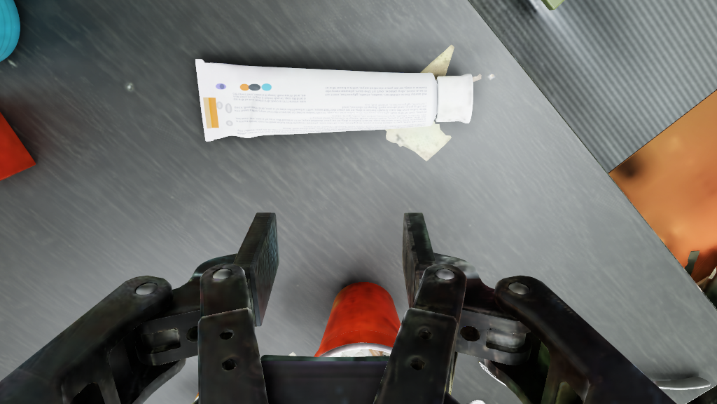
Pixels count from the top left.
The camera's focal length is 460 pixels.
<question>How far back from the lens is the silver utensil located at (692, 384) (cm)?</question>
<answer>It's about 37.5 centimetres away.</answer>
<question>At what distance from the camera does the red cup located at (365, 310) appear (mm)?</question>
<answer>Approximately 307 millimetres.</answer>
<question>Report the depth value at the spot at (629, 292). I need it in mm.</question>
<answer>Approximately 359 millimetres.</answer>
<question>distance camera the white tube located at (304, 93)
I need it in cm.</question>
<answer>Looks like 28.2 centimetres.</answer>
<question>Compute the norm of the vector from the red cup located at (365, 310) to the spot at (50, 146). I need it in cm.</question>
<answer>My estimate is 24.6 centimetres.</answer>
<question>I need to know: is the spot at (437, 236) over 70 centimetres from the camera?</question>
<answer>no</answer>
